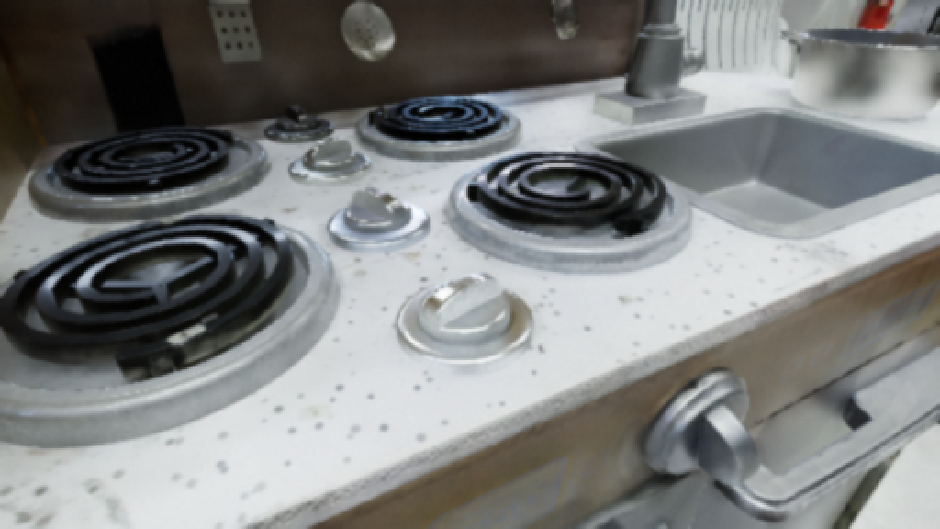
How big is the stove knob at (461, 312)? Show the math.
Physical size ≈ 3.5 cm
Edges: (422, 326), (506, 297)
Size in pixels = sqrt((506 - 422)^2 + (326 - 297)^2) = 89 px
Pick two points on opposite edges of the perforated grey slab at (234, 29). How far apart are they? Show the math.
Physical size ≈ 2.7 cm
Edges: (216, 34), (254, 25)
Size in pixels = sqrt((254 - 216)^2 + (34 - 25)^2) = 39 px
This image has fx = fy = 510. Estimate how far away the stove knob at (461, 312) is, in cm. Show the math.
Depth = focal length * physical size / size in pixels = 510 * 3.5 / 89 = 20.1 cm
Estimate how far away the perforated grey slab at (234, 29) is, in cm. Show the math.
Depth = focal length * physical size / size in pixels = 510 * 2.7 / 39 = 35.3 cm
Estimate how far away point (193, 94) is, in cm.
41.3
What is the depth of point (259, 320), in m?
0.185
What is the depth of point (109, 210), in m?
0.274
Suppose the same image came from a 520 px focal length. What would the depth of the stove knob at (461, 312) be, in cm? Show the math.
Depth = focal length * physical size / size in pixels = 520 * 3.5 / 89 = 20.4 cm
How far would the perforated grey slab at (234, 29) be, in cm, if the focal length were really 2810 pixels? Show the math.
Depth = focal length * physical size / size in pixels = 2810 * 2.7 / 39 = 194.5 cm
